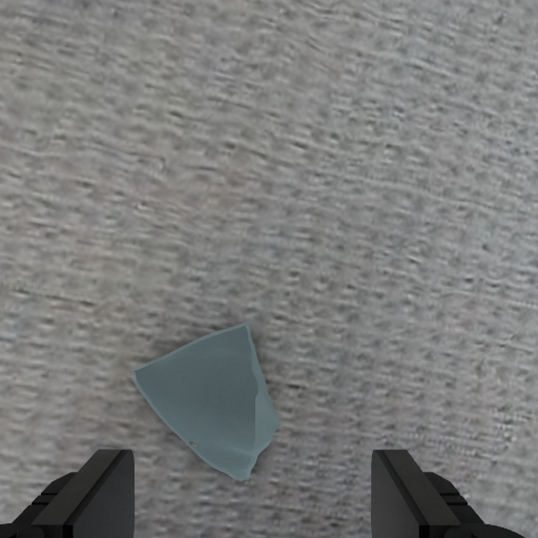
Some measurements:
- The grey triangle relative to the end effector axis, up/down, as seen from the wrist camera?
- Up 9 mm
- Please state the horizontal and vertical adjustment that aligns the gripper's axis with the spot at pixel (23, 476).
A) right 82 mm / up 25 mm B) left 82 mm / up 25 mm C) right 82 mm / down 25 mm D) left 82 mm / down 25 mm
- D
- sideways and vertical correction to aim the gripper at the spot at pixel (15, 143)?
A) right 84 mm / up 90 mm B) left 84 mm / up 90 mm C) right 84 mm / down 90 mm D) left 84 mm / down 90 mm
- B
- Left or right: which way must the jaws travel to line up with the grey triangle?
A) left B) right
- A
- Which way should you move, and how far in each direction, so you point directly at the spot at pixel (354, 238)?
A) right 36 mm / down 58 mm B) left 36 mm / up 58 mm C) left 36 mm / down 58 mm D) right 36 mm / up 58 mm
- D
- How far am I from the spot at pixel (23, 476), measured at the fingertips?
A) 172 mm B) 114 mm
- B
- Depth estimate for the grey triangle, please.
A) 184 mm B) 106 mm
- A
